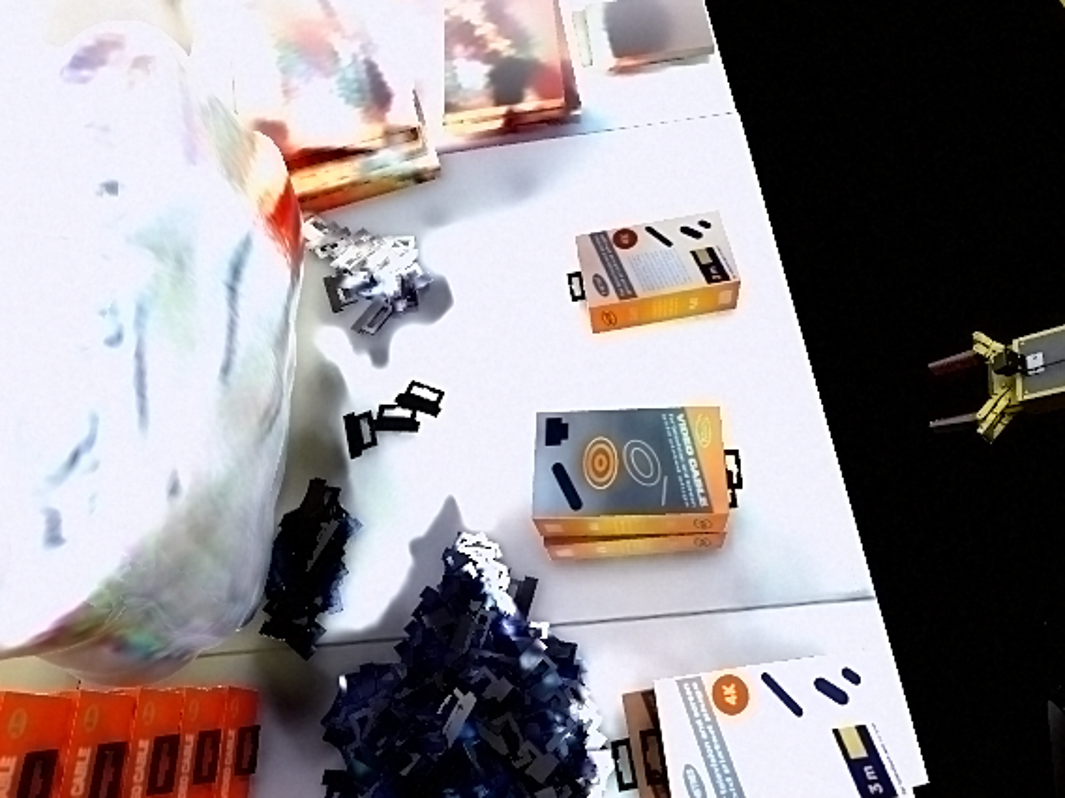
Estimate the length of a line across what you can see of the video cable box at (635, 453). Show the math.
Physical size ≈ 10.6 cm
Edges: (634, 408), (638, 533)
Apparent size = sqrt((638 - 634)^2 + (533 - 408)^2) = 125 px
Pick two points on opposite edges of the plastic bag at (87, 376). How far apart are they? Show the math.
Physical size ≈ 48.7 cm
Edges: (63, 668), (117, 20)
Apparent size = sqrt((117 - 63)^2 + (668 - 20)^2) = 650 px
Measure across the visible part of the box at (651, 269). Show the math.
Physical size ≈ 10.9 cm
Edges: (643, 223), (661, 322)
Apparent size = sqrt((661 - 643)^2 + (322 - 223)^2) = 101 px
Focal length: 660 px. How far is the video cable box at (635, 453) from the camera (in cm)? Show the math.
Distance = focal length * physical size / apparent size = 660 * 10.6 / 125 = 56.0 cm
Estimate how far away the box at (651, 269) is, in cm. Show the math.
Distance = focal length * physical size / apparent size = 660 * 10.9 / 101 = 71.2 cm
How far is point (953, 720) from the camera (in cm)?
120.6
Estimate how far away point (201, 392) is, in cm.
48.2
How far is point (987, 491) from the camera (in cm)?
137.7
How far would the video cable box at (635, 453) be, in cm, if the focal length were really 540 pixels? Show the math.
Distance = focal length * physical size / apparent size = 540 * 10.6 / 125 = 45.8 cm
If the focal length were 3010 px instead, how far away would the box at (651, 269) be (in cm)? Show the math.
Distance = focal length * physical size / apparent size = 3010 * 10.9 / 101 = 324.8 cm
